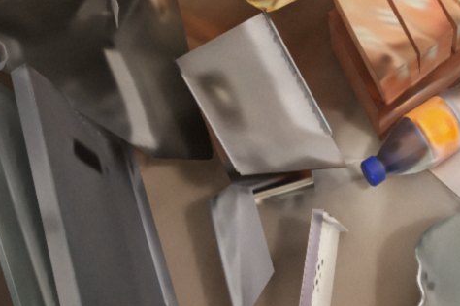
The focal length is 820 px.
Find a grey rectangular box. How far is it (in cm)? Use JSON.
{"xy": [264, 97], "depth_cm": 75.1}
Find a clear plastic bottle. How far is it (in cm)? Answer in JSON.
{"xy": [423, 131], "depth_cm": 78.4}
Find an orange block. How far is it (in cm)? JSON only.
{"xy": [371, 18], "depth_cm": 75.0}
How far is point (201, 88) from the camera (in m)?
0.763
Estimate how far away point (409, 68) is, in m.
0.747
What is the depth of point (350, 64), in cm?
82.9
